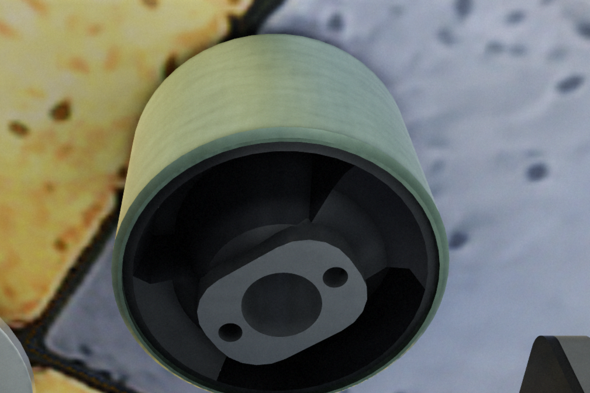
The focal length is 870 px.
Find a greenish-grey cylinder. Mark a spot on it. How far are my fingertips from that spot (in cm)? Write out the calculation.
Where the fingertips would meet: pixel (254, 352), depth ≈ 14.3 cm
Greenish-grey cylinder: pixel (262, 161), depth ≈ 16.0 cm
Ahead = object depth − fingertip depth = 16.0 − 14.3 = 1.7 cm
Right of the fingertips ≈ 0.2 cm
Down from the fingertips ≈ -3.4 cm
Total distance = √(ahead² + right² + down²) = √(1.7² + 0.2² + (-3.4)²) = 3.8 cm
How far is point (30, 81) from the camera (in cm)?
19.3
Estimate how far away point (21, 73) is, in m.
0.192
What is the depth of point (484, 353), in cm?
23.9
